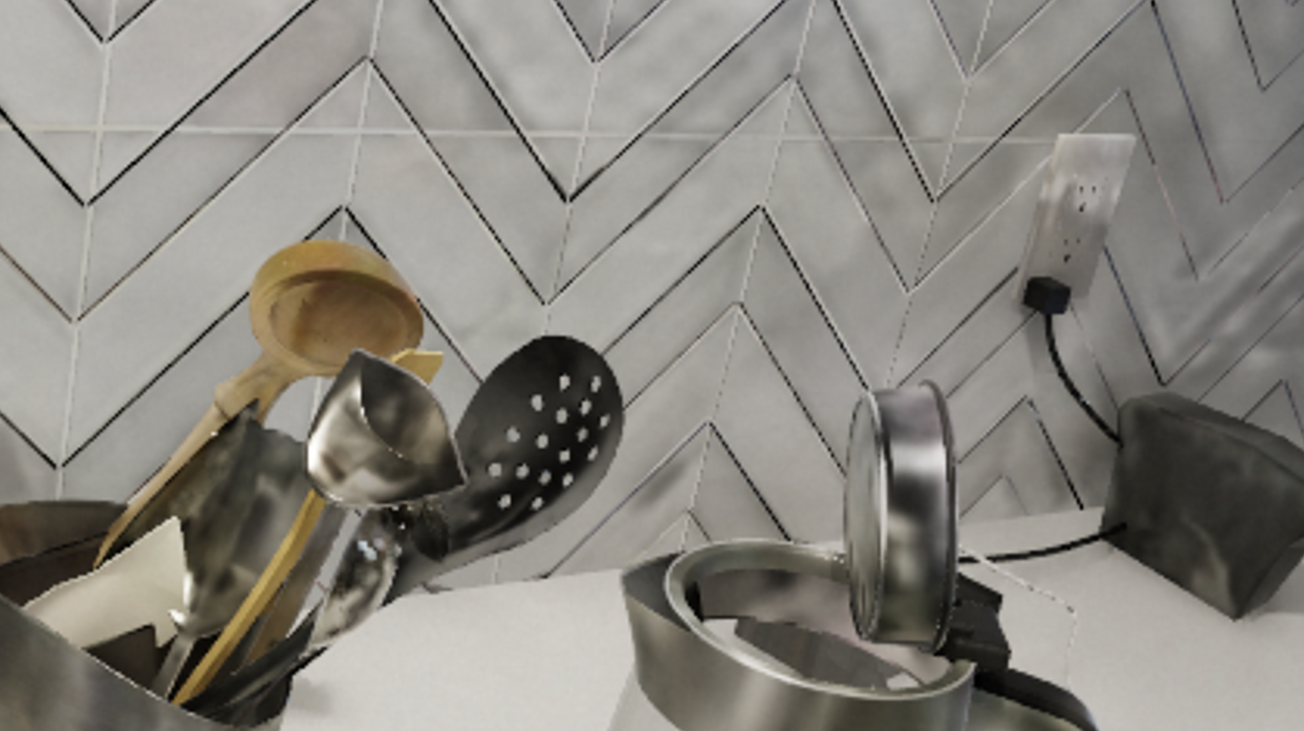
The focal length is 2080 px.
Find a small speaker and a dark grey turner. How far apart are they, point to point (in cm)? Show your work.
Small speaker: pixel (1274, 499), depth ~ 143.0 cm
Dark grey turner: pixel (197, 468), depth ~ 90.0 cm
Gap across the image ~ 66.7 cm
Depth gap = 143.0 - 90.0 = 53.0 cm
Distance = sqrt(gap across the image**2 + depth gap**2) = sqrt(66.7**2 + 53.0**2) = 85.2 cm
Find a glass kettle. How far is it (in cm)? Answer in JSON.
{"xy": [863, 664], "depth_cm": 89.6}
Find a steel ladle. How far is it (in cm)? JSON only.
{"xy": [356, 465], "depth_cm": 76.8}
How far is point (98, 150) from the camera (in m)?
1.038
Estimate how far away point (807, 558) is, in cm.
87.6
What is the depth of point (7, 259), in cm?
103.7
